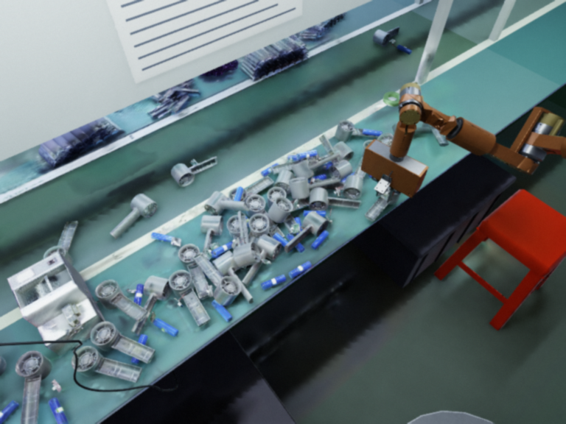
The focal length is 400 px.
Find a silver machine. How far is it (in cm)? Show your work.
Pixel: (64, 314)
Edges: (26, 320), (87, 287)
Size in pixels = sqrt((87 - 26)^2 + (320 - 287)^2) = 69 px
Actual size ≈ 15.2 cm
Depth = focal length * actual size / size in pixels = 400 * 15.2 / 69 = 88.1 cm
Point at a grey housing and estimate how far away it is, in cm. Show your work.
Pixel: (184, 284)
Edges: (175, 270), (202, 325)
Size in pixels = sqrt((202 - 175)^2 + (325 - 270)^2) = 61 px
Actual size ≈ 15.1 cm
Depth = focal length * actual size / size in pixels = 400 * 15.1 / 61 = 99.0 cm
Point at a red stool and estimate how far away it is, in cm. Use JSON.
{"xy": [544, 249], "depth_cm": 142.5}
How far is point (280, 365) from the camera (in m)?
1.613
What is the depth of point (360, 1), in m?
1.018
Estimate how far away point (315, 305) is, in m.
1.767
